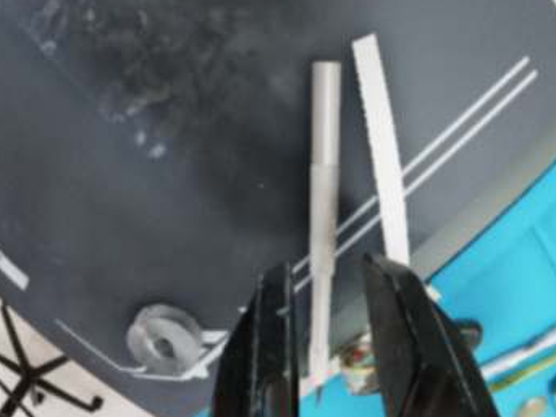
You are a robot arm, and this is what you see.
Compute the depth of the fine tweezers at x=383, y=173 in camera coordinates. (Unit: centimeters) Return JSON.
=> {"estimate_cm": 10.8}
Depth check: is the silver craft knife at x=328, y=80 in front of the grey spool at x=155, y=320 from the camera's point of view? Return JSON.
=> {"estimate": true}
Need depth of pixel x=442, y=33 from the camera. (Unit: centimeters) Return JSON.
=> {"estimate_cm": 9.6}
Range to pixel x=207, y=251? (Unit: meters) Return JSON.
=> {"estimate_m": 0.123}
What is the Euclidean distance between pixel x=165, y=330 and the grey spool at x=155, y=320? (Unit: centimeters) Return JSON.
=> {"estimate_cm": 0.5}
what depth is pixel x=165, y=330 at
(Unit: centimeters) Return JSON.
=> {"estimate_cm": 12.4}
